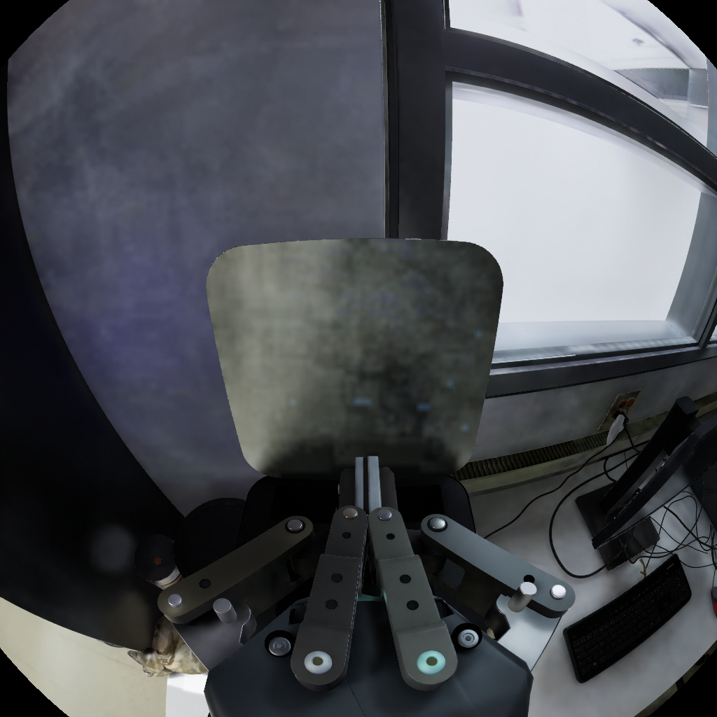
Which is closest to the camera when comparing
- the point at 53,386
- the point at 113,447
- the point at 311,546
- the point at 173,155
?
the point at 311,546

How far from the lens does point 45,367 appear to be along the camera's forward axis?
10.16 inches

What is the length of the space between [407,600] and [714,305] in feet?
3.783

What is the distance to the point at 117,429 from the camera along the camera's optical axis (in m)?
0.402

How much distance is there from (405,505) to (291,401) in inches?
6.34

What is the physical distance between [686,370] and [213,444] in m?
1.320

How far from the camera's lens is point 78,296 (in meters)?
0.272

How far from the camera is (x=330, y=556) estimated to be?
80mm

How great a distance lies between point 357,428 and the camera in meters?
0.244

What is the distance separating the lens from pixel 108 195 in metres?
0.218

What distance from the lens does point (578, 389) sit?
0.603 m

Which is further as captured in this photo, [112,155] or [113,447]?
[113,447]

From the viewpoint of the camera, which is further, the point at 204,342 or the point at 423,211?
the point at 423,211

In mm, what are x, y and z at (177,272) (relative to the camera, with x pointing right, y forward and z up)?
(-185, 280, 88)

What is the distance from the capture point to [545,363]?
541mm

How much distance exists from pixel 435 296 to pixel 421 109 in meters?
0.261

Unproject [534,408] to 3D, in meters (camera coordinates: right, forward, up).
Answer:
(0.386, 0.618, -0.110)

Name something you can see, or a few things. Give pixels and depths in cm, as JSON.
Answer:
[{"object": "wall outlet", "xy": [621, 401], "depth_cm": 65.6}, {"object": "black keyboard", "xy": [577, 634], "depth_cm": 37.7}]
